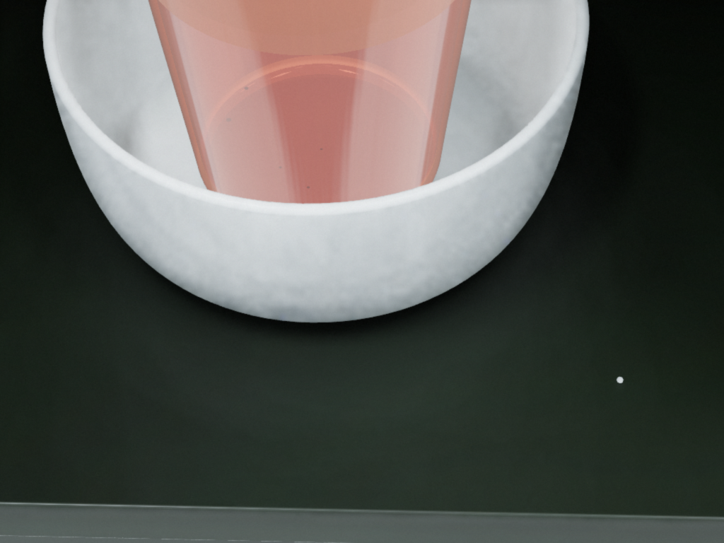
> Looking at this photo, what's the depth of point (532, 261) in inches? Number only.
19.0
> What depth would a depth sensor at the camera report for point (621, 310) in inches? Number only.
18.7
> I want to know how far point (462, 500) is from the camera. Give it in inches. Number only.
17.4
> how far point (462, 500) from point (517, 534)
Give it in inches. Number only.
0.5
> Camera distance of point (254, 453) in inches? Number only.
17.8
